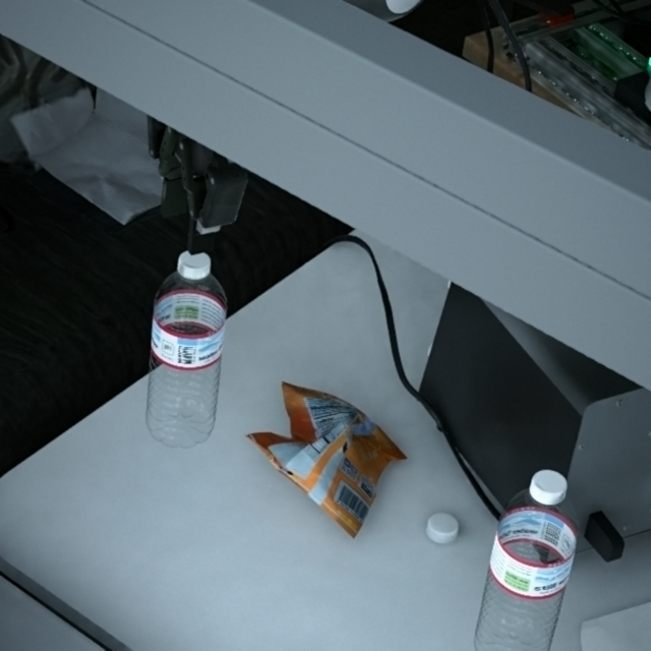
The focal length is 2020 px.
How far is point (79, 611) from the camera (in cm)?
165.0
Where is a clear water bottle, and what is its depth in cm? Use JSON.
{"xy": [516, 578], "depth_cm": 156.7}
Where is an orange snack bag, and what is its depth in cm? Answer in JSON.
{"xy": [339, 436], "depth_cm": 175.1}
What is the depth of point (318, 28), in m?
0.917
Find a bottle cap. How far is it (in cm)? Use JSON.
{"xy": [436, 529], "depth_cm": 174.8}
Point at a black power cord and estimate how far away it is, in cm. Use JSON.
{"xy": [401, 369], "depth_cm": 186.0}
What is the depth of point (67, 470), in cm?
177.6
